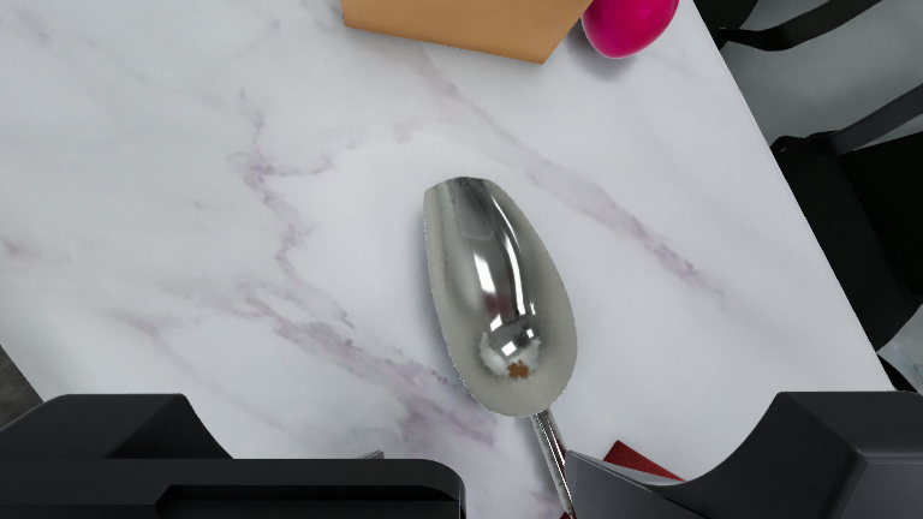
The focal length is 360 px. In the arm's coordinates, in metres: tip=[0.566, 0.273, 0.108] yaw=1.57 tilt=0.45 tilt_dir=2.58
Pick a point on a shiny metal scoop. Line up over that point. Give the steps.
Shiny metal scoop: pixel (487, 314)
Going straight down, the gripper lands at: (426, 362)
Gap right in the image ≈ 0.052 m
Gap up in the image ≈ 0.039 m
Image right, in the arm's axes = (cos(yaw), sin(yaw)) = (cos(1.57), sin(1.57)) = (0.001, 1.000)
Image up, in the arm's axes = (-sin(yaw), cos(yaw)) = (-1.000, 0.001)
Move = gap right × image right + gap up × image up = 0.052 × (0.001, 1.000) + 0.039 × (-1.000, 0.001) = (-0.039, 0.052) m
Target = tip + move = (0.566, 0.273) + (-0.039, 0.052) = (0.527, 0.325) m
Length of the move = √((-0.039)² + 0.052²) = 0.065 m
Already lined up (within 0.02 m)? 0.065 ≥ 0.02, so no
